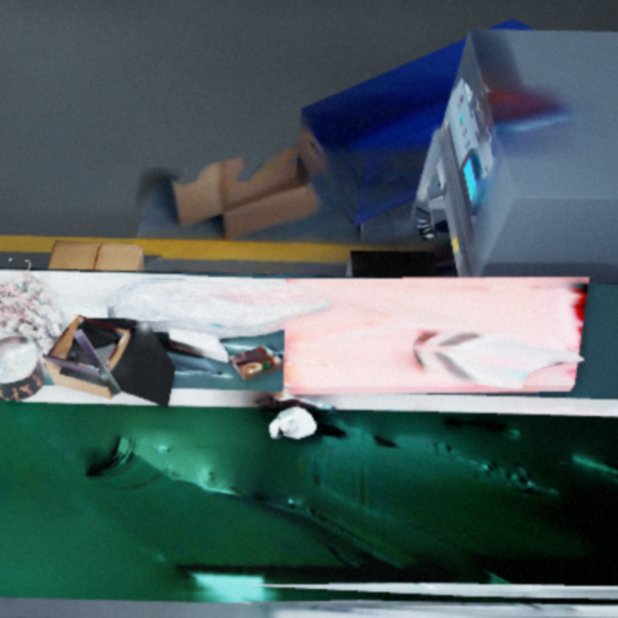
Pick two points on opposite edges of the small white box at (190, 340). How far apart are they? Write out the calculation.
Physical size ≈ 14.0 cm
Opposite edges: (170, 336), (224, 349)
Apparent size = √((224 − 170)² + (349 − 336)²) = 56 px
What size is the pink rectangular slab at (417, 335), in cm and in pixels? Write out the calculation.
Physical size ≈ 74.4 cm
Opposite edges: (284, 336), (580, 334)
Apparent size = √((580 − 284)² + (336 − 334)²) = 296 px
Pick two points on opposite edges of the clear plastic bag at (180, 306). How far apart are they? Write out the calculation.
Physical size ≈ 51.7 cm
Opposite edges: (107, 301), (308, 315)
Apparent size = √((308 − 107)² + (315 − 301)²) = 201 px
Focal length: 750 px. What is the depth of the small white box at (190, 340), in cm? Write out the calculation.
Distance from the camera = focal length × physical size / apparent size = 750 × 14.0 / 56 = 187.5 cm
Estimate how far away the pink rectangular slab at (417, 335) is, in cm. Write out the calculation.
Distance from the camera = focal length × physical size / apparent size = 750 × 74.4 / 296 = 188.5 cm
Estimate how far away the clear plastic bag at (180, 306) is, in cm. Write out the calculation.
Distance from the camera = focal length × physical size / apparent size = 750 × 51.7 / 201 = 192.9 cm
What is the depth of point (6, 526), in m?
1.606
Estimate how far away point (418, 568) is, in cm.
157.1
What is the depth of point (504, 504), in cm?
165.5
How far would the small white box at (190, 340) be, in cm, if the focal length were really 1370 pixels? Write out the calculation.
Distance from the camera = focal length × physical size / apparent size = 1370 × 14.0 / 56 = 342.5 cm
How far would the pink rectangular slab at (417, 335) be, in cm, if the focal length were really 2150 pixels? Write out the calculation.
Distance from the camera = focal length × physical size / apparent size = 2150 × 74.4 / 296 = 540.4 cm
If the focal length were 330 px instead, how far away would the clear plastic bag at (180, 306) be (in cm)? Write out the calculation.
Distance from the camera = focal length × physical size / apparent size = 330 × 51.7 / 201 = 84.9 cm
